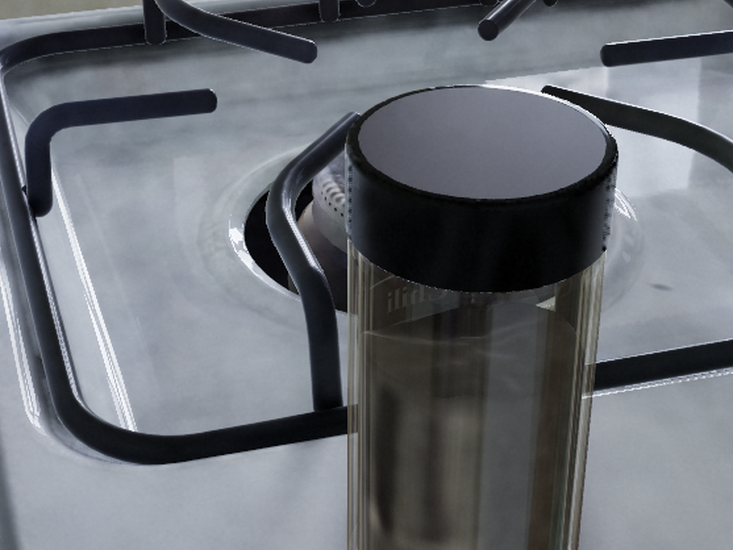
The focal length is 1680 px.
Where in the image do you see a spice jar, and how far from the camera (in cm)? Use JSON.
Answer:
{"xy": [475, 278], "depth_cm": 26.4}

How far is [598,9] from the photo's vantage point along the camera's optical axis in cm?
59.1

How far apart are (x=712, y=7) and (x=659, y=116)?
0.613 feet

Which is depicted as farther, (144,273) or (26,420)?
(144,273)

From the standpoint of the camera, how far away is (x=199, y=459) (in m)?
0.354

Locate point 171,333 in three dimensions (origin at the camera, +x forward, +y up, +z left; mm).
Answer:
(437, -15, 51)

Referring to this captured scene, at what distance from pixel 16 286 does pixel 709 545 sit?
0.604 feet

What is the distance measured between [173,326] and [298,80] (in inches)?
5.81

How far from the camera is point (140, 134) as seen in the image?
1.754ft

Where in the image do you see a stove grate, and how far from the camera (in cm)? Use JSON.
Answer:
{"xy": [32, 184], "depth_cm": 43.9}

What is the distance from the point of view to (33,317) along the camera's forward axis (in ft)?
1.309

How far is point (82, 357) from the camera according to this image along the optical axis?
411mm

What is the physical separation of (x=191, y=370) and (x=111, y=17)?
176 mm

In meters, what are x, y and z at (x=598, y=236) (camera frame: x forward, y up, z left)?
(0.271, 0.006, -0.037)

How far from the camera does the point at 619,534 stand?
33.3 cm

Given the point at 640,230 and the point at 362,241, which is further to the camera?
the point at 640,230

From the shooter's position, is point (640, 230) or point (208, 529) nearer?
point (208, 529)

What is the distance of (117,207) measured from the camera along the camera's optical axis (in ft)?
1.622

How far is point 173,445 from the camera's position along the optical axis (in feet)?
1.164
